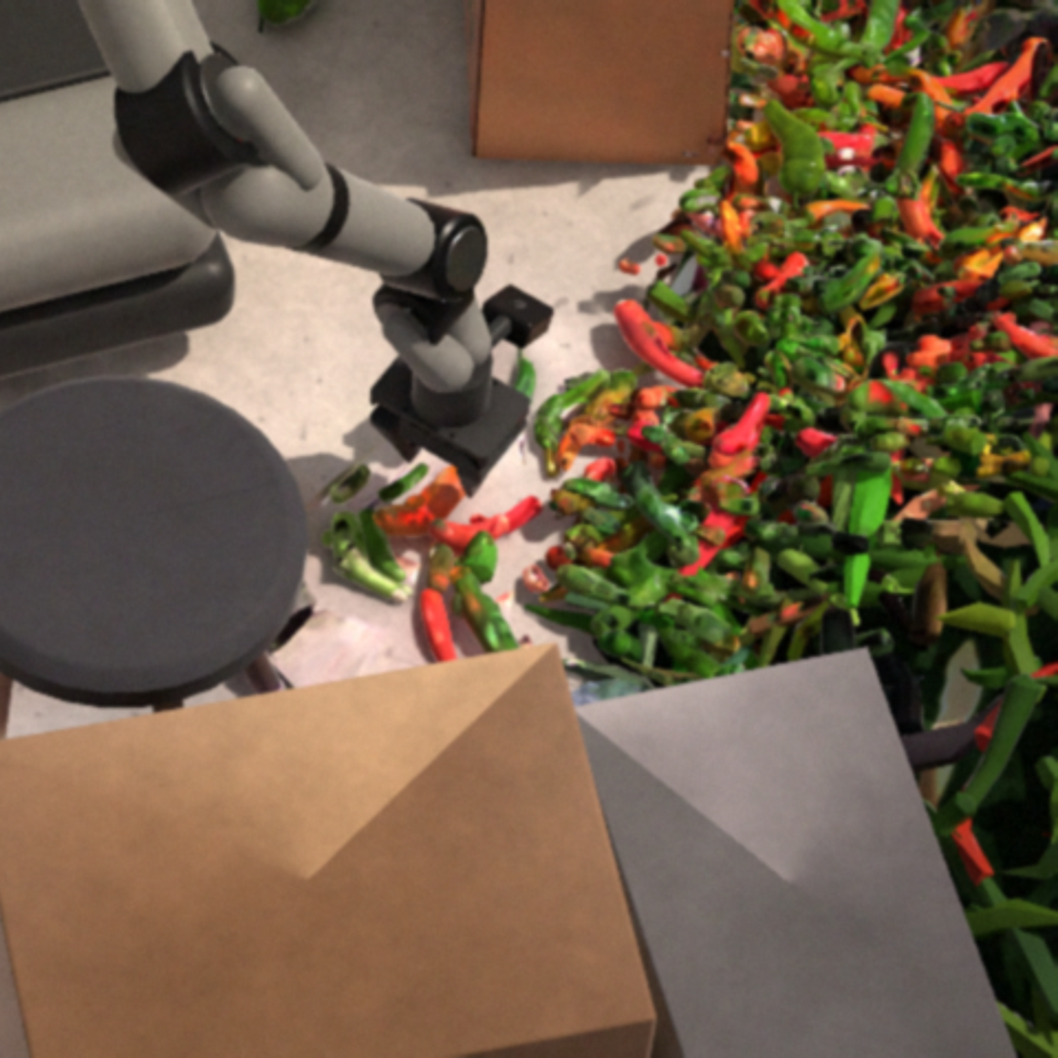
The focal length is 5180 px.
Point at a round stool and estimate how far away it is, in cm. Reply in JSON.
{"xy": [91, 591], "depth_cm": 339.4}
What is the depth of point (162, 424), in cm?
347.0
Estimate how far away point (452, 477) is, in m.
3.853
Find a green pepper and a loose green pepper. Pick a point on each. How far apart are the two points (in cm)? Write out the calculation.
Green pepper: pixel (801, 159), depth ~ 398.2 cm
Loose green pepper: pixel (355, 560), depth ~ 381.3 cm
Offset across the image ~ 46.0 cm
Depth offset = 398.2 - 381.3 = 16.9 cm
Straight-line distance = sqrt(offset across the image**2 + depth offset**2) = sqrt(46.0**2 + 16.9**2) = 49.0 cm
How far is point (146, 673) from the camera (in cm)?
336.4
